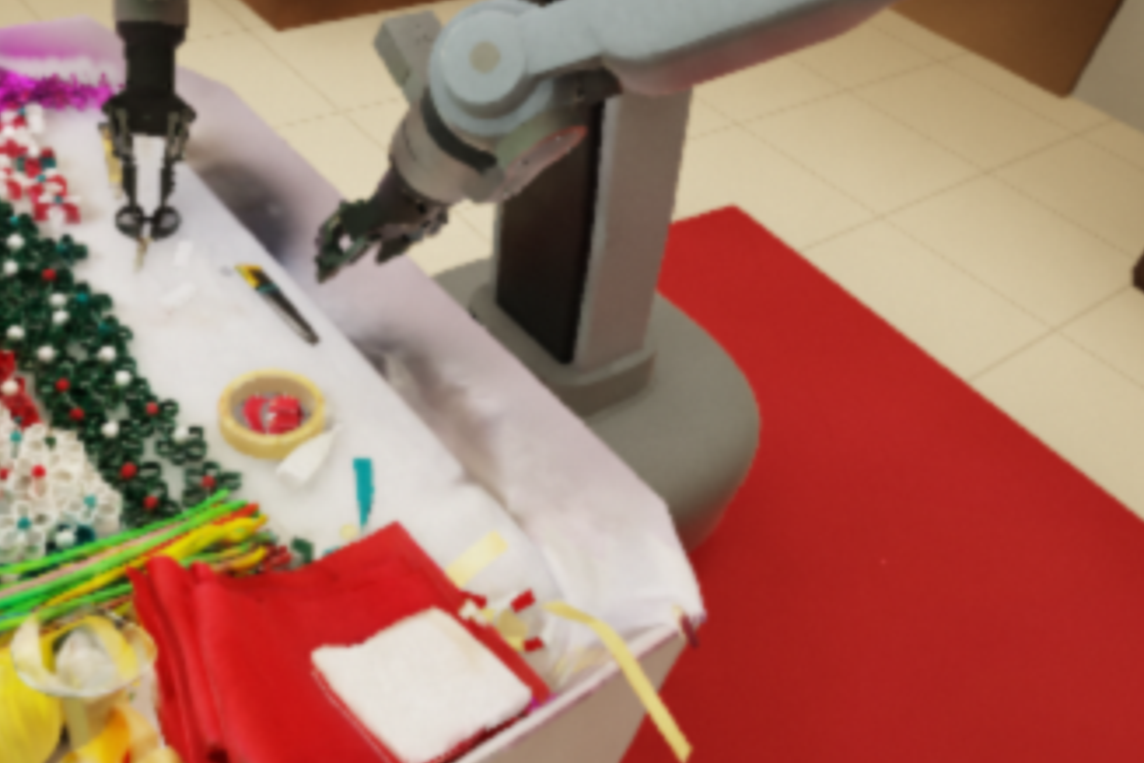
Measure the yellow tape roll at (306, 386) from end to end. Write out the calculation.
Physical size ≈ 9.1 cm
Edges: (217, 413), (324, 413)
Size in pixels = 324 - 217 = 107 px
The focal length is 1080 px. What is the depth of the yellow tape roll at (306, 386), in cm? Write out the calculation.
Depth = focal length · physical size / size in pixels = 1080 · 9.1 / 107 = 91.9 cm
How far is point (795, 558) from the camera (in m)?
1.69
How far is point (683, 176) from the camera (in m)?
2.51
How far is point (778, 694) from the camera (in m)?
1.50
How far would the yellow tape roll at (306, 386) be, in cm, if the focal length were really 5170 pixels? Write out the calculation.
Depth = focal length · physical size / size in pixels = 5170 · 9.1 / 107 = 439.7 cm
